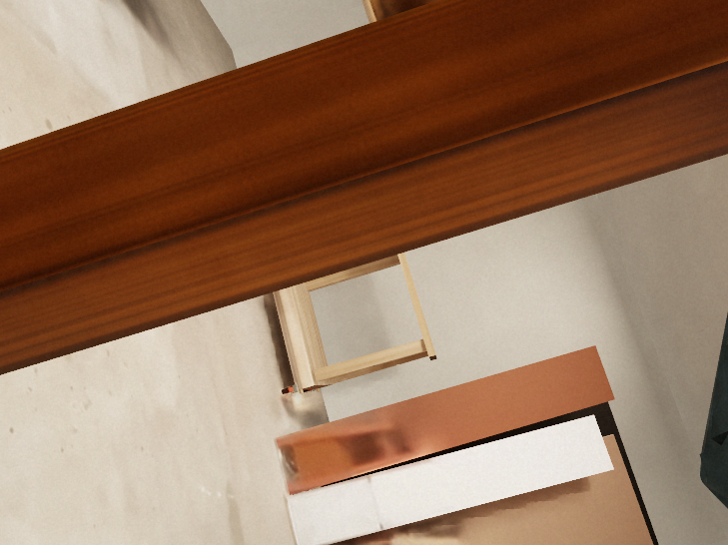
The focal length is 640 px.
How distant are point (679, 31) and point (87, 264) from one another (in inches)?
5.62

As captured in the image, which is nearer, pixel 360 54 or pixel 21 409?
pixel 360 54

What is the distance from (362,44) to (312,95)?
18 mm

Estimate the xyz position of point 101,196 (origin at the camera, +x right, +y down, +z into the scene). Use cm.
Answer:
(-6.4, -1.9, 15.5)

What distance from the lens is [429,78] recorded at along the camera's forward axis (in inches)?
5.94

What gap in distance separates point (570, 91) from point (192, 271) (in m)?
0.099

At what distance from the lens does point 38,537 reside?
4.299 feet

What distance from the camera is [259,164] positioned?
5.91 inches

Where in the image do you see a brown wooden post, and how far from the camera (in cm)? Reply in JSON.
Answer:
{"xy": [443, 112], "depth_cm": 14.6}

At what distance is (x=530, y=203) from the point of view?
17.2cm

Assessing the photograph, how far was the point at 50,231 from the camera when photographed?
154 mm

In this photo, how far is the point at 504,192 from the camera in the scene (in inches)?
6.45

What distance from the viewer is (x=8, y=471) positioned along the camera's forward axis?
128.1 centimetres

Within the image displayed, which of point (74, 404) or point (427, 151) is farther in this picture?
point (74, 404)

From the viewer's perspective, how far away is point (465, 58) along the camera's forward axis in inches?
5.96

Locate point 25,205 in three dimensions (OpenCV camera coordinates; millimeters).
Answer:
(-85, -17, 159)

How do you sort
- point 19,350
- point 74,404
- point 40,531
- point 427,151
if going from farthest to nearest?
point 74,404 > point 40,531 > point 19,350 > point 427,151
